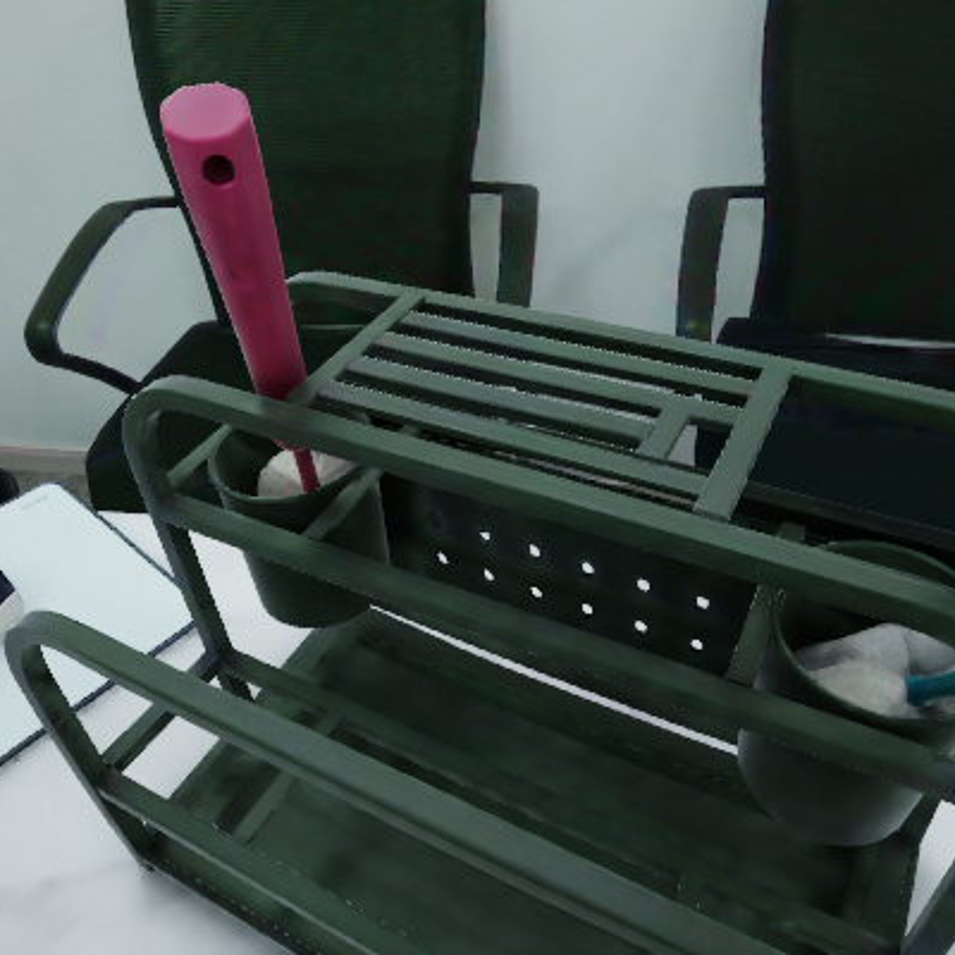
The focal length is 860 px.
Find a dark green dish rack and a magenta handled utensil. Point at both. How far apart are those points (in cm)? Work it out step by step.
Dark green dish rack: pixel (407, 779), depth ≈ 24.0 cm
Magenta handled utensil: pixel (206, 173), depth ≈ 22.0 cm
Offset in the image plane ≈ 17.0 cm
Depth offset = 24.0 − 22.0 = 2.0 cm
Straight-line distance = √(offset in the image plane² + depth offset²) = √(17.0² + 2.0²) = 17.1 cm
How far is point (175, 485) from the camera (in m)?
0.38
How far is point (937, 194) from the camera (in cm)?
104.7
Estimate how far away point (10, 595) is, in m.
0.56
